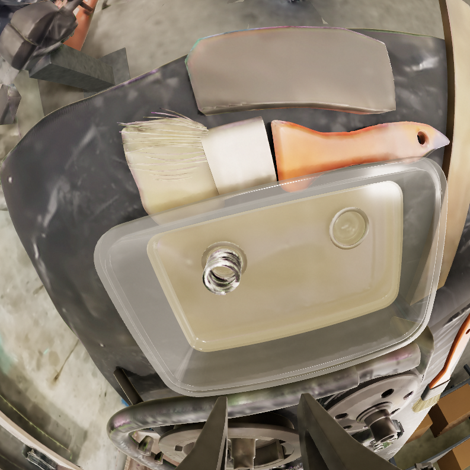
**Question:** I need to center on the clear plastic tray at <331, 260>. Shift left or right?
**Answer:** Right.

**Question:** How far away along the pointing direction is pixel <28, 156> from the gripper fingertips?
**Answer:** 63 millimetres.

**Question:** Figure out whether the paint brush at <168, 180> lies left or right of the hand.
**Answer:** Left.

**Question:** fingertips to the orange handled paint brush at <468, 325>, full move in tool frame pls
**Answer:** Right: 222 millimetres, down: 41 millimetres, forward: 71 millimetres.

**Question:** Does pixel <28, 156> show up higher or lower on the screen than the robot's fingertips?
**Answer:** Higher.

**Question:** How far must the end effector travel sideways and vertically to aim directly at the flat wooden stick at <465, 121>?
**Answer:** Right: 136 millimetres, up: 133 millimetres.

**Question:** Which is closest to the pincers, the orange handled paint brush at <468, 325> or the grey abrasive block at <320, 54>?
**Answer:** The grey abrasive block.

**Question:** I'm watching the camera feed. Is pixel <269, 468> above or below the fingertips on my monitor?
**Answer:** Below.

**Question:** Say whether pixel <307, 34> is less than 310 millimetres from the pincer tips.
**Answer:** Yes.

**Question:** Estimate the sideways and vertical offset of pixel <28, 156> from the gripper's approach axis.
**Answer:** Left: 145 millimetres, up: 107 millimetres.

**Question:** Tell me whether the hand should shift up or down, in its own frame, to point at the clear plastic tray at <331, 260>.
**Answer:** Up.

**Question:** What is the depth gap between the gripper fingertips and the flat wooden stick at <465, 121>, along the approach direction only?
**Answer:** 55 millimetres.

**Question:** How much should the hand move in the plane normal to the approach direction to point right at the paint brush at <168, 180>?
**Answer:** Left: 43 millimetres, up: 82 millimetres.

